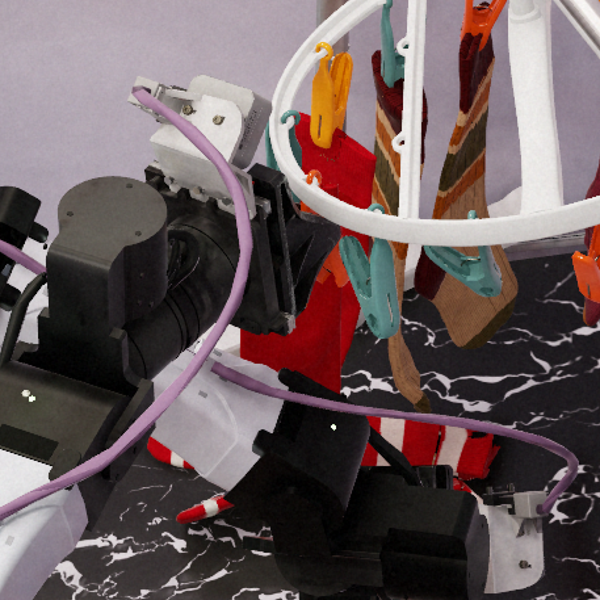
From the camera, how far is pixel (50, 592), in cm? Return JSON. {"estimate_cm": 211}
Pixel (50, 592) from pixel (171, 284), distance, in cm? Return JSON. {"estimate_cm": 52}
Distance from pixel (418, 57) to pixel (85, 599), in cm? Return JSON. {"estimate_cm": 48}
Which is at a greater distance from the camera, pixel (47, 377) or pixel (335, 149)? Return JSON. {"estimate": "pixel (335, 149)"}
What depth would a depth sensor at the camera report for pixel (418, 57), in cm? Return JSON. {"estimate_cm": 185}
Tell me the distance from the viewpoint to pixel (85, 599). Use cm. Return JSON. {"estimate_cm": 210}
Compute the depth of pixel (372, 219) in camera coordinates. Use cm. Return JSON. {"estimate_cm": 172}
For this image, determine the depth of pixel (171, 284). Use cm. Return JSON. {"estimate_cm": 164}
